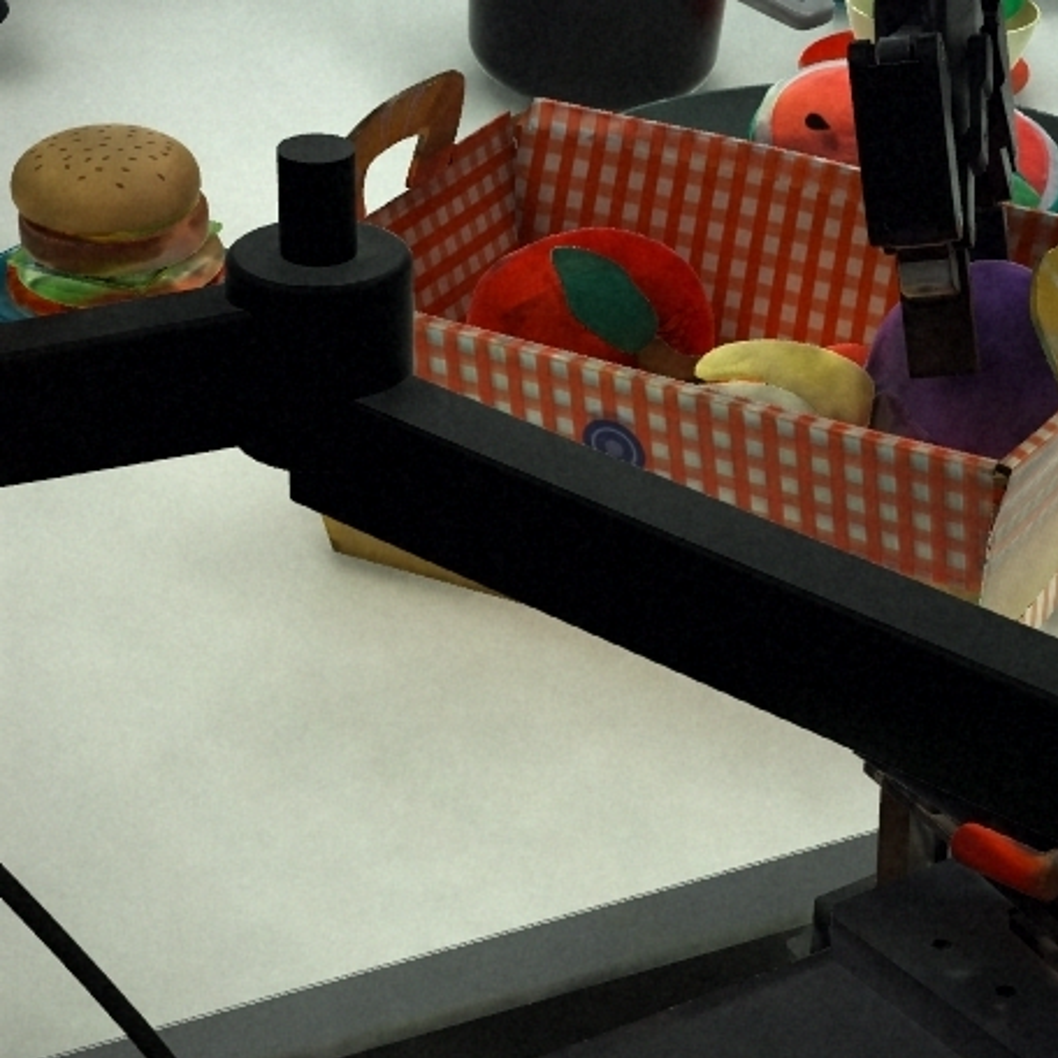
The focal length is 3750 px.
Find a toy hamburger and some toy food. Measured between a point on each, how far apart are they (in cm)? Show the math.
Toy hamburger: pixel (128, 163), depth ≈ 132.5 cm
Toy food: pixel (75, 256), depth ≈ 132.3 cm
Difference in the image plane ≈ 3.8 cm
Depth difference = 132.5 - 132.3 = 0.2 cm
Total distance = sqrt(difference in the image plane^2 + depth difference^2) = sqrt(3.8^2 + 0.2^2) = 3.8 cm
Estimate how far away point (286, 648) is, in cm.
115.5
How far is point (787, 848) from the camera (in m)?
1.064
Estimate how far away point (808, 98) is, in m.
1.406
